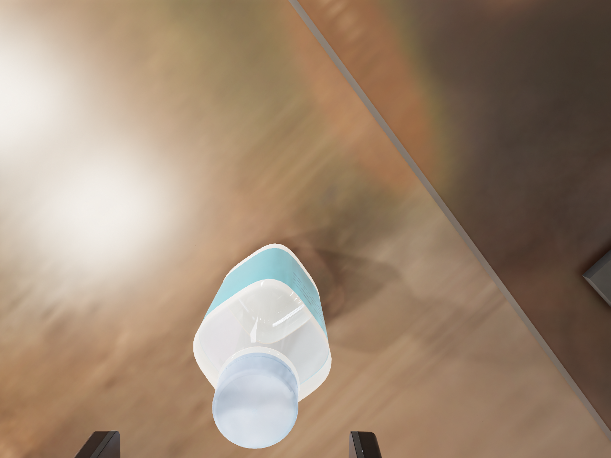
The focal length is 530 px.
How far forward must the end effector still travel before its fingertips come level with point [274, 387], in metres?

0.028

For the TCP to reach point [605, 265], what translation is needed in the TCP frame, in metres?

right: 0.223 / up: 0.026 / forward: 0.189

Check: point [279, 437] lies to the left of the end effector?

No.

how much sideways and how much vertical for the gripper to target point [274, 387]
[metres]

right: 0.010 / up: 0.009

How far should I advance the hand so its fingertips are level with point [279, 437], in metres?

0.030

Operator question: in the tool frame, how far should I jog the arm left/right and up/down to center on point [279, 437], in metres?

right: 0.012 / down: 0.010

